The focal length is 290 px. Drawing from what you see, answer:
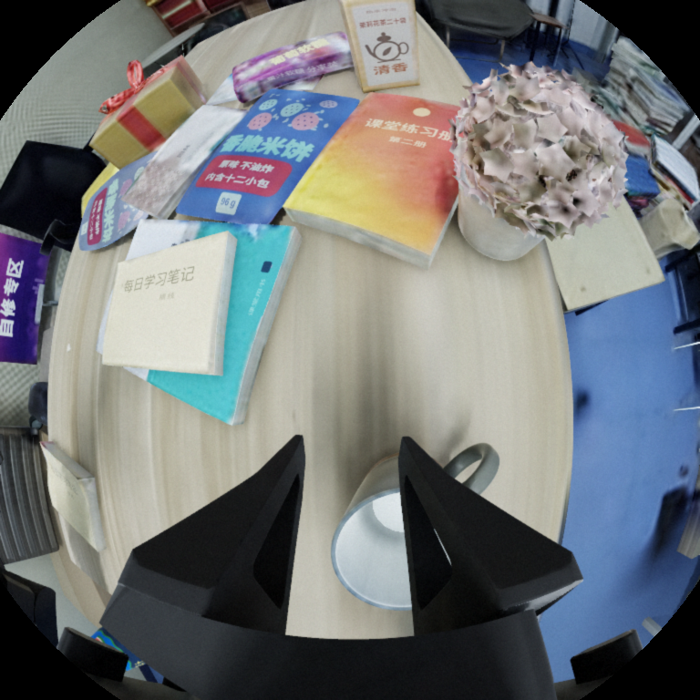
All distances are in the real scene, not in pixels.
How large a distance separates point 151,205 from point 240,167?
0.498ft

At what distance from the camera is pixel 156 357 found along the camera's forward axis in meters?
0.24

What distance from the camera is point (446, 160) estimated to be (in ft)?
0.75

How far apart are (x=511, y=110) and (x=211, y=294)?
267 millimetres

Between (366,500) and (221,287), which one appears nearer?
(366,500)

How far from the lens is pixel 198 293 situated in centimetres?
24.5

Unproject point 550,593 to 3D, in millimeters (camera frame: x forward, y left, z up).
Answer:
(26, -32, -40)

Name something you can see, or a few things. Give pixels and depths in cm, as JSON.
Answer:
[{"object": "pink flowers", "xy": [523, 162], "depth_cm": 10.5}, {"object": "teal book", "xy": [221, 400], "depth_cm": 23.9}, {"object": "orange book", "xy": [382, 162], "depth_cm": 24.4}, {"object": "gold gift box", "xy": [173, 85], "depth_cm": 26.4}]

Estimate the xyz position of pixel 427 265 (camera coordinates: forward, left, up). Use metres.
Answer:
(0.235, -0.067, 0.072)

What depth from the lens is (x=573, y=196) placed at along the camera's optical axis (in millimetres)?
108

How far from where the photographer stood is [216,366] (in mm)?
232

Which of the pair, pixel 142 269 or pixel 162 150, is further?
pixel 162 150

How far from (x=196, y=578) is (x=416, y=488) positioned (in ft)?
0.21

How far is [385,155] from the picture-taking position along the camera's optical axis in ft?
0.80

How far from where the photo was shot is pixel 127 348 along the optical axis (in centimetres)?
25.8

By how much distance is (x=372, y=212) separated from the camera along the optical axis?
230 mm

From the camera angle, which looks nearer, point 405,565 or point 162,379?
point 405,565

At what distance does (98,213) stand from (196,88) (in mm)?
307
